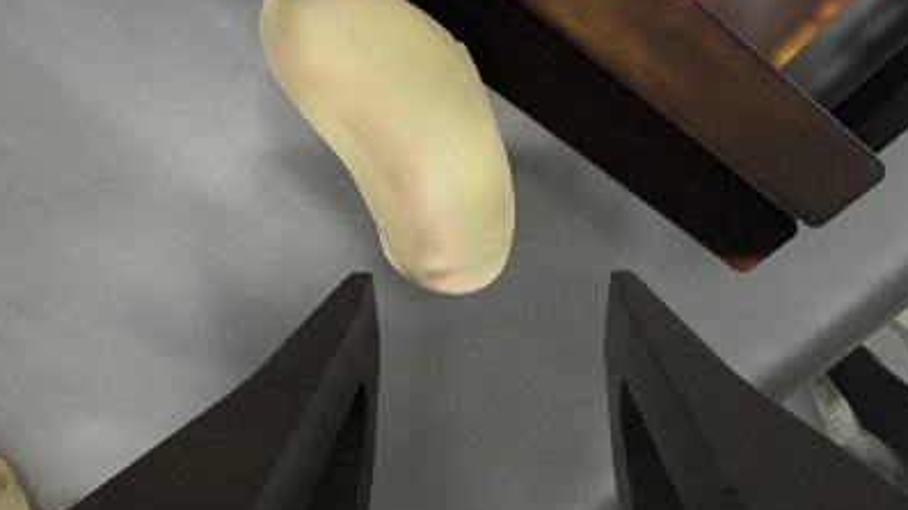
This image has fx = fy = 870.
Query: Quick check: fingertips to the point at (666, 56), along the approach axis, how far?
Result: The point at (666, 56): 6.2 cm.
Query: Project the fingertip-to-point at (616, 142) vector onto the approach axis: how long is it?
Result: Approximately 6.7 cm.
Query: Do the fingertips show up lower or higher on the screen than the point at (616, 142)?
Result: In the image, the fingertips appear lower than the point at (616, 142).
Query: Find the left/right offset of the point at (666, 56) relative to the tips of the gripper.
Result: About 3.3 cm to the right.
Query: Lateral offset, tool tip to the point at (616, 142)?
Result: For the point at (616, 142): 2.7 cm to the right.
